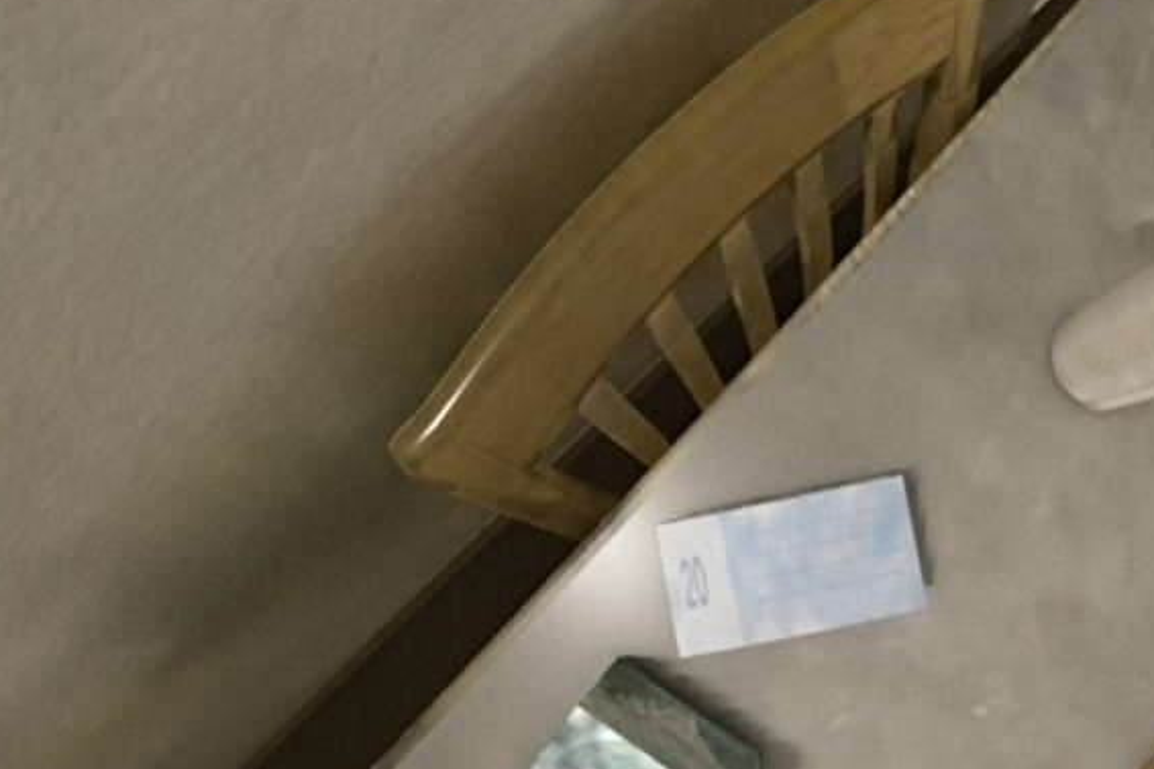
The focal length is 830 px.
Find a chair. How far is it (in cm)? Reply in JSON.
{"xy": [851, 82], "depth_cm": 43.3}
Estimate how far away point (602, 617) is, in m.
0.48
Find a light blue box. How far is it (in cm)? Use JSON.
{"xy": [788, 559], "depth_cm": 40.2}
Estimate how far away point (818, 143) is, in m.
0.47
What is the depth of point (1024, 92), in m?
0.51
